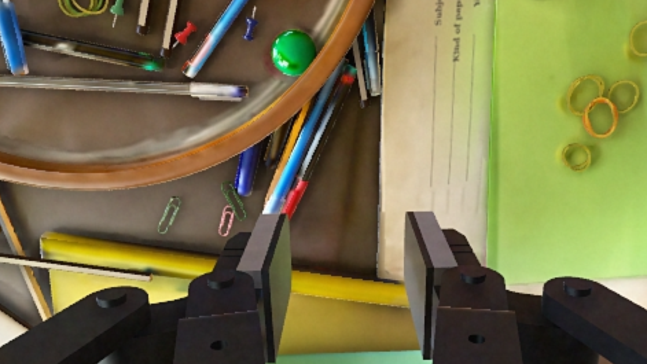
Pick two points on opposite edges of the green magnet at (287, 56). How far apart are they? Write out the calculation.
Physical size ~ 3.1 cm
Endpoints: (276, 68), (308, 35)
Size in pixels = sqrt((308 - 276)**2 + (68 - 35)**2) = 46 px
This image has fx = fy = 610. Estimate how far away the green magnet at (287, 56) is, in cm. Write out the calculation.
Distance from the camera = focal length * physical size / size in pixels = 610 * 3.1 / 46 = 41.1 cm
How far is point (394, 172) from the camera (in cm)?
45.3
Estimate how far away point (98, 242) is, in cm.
46.8
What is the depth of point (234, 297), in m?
0.109
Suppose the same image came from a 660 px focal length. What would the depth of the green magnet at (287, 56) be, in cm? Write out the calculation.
Distance from the camera = focal length * physical size / size in pixels = 660 * 3.1 / 46 = 44.5 cm
